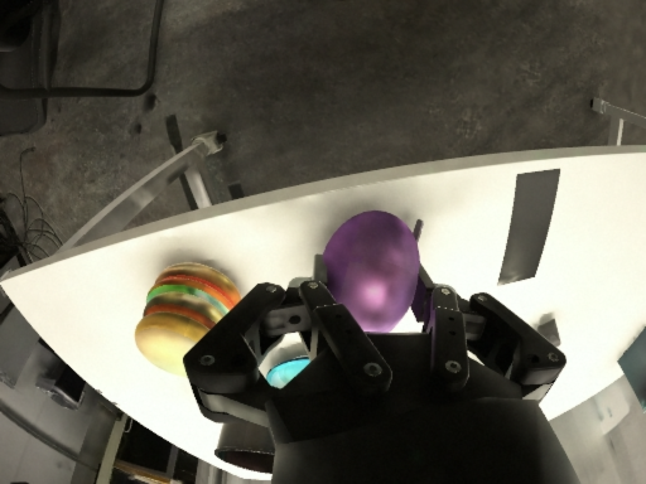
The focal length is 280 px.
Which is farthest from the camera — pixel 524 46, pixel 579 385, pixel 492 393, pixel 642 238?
pixel 524 46

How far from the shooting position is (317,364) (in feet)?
0.273

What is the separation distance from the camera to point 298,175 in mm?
973

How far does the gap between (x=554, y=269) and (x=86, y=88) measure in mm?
931

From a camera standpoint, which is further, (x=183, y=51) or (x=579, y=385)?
(x=183, y=51)

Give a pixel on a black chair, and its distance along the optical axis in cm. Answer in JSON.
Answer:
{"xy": [35, 117], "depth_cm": 37.6}

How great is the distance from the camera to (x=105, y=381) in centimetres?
31.9

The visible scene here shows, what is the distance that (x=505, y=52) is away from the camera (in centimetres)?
70.4

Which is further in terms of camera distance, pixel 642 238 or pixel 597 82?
pixel 597 82

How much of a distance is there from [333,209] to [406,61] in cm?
85.3

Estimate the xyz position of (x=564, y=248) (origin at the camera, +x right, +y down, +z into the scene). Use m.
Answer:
(0.227, 0.007, 0.198)

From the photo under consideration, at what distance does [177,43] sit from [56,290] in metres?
0.871

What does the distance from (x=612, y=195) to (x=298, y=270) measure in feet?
0.995

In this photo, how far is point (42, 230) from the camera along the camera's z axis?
1.009m

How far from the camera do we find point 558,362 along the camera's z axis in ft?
0.239

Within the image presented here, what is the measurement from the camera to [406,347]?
0.092m

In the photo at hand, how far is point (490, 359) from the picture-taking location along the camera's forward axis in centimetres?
10.6

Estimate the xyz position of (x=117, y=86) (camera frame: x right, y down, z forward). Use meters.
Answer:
(-0.747, -0.568, 0.729)
